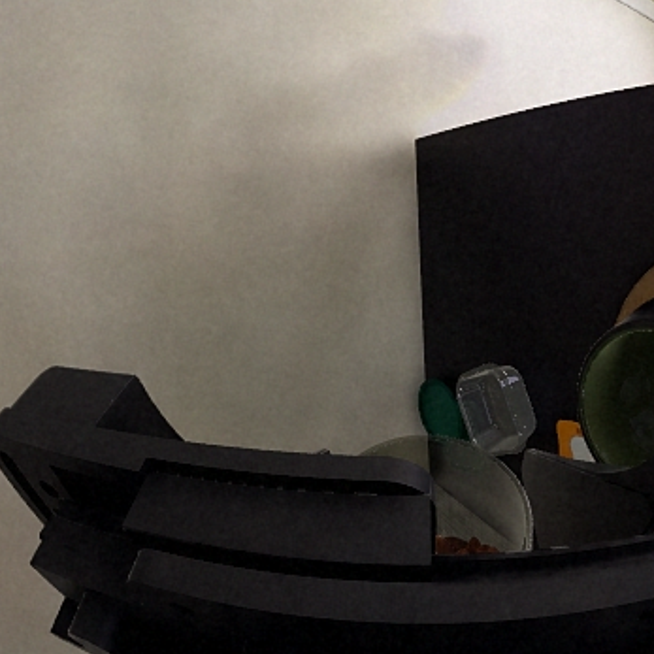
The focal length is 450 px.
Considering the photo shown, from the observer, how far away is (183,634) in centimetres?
4.0

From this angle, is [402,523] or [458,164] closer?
[402,523]

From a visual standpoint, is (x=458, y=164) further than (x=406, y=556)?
Yes

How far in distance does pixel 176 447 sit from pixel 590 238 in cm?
33.8

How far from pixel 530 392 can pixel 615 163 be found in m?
0.223

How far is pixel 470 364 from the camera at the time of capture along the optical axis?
1.554 ft

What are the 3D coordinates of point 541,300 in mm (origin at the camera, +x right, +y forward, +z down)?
(183, 358, -21)

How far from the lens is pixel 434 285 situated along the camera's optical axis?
20.25 inches

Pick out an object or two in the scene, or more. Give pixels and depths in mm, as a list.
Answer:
- small clear tub [498,419]: 440 mm

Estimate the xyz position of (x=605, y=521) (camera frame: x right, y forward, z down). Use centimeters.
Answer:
(5.5, 7.6, 4.2)

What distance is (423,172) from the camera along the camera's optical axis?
0.496 metres

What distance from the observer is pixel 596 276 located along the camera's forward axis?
29.7 centimetres

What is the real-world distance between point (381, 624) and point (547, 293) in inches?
14.66

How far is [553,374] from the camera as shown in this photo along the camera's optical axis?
1.176ft

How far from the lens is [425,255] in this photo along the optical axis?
20.58 inches

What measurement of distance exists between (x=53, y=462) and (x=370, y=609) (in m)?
0.040

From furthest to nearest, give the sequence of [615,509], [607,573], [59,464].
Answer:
[615,509] → [59,464] → [607,573]

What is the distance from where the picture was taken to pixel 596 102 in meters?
0.261
